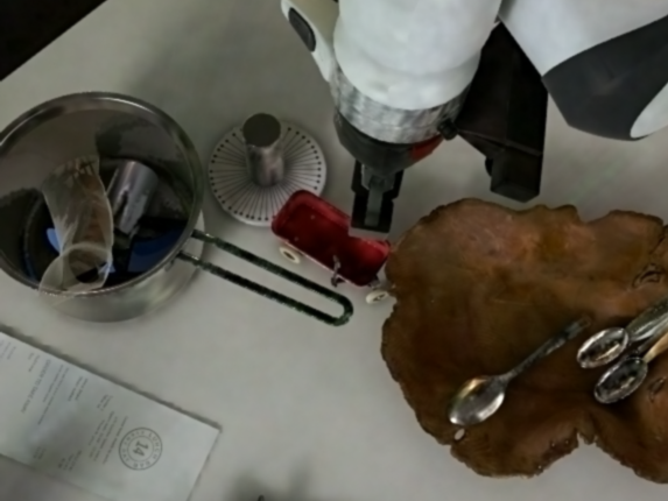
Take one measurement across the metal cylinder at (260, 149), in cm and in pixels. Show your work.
Physical size ≈ 3.2 cm
Opposite edges: (244, 151), (283, 148)
Size in the image = √((283 - 244)² + (151 - 148)²) = 39 px
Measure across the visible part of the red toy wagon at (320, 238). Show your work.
Physical size ≈ 9.7 cm
Opposite edges: (278, 212), (376, 273)
Size in the image = √((376 - 278)² + (273 - 212)²) = 115 px
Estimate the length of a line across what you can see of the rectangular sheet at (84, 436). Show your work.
Physical size ≈ 8.4 cm
Opposite edges: (65, 480), (110, 381)
Size in the image = √((110 - 65)² + (480 - 381)²) = 109 px
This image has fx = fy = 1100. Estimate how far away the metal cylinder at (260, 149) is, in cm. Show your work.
Distance from the camera = focal length · physical size / size in the image = 1100 · 3.2 / 39 = 90.3 cm
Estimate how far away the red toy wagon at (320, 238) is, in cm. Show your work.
Distance from the camera = focal length · physical size / size in the image = 1100 · 9.7 / 115 = 92.8 cm
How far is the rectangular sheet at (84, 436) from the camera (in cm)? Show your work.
Distance from the camera = focal length · physical size / size in the image = 1100 · 8.4 / 109 = 84.8 cm
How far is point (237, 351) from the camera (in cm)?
92.1
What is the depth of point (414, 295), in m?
0.912
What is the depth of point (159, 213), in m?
0.957
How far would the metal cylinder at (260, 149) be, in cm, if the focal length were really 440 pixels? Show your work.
Distance from the camera = focal length · physical size / size in the image = 440 · 3.2 / 39 = 36.1 cm
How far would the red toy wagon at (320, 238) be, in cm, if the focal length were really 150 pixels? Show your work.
Distance from the camera = focal length · physical size / size in the image = 150 · 9.7 / 115 = 12.7 cm
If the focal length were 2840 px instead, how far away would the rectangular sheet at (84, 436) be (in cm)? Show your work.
Distance from the camera = focal length · physical size / size in the image = 2840 · 8.4 / 109 = 218.9 cm
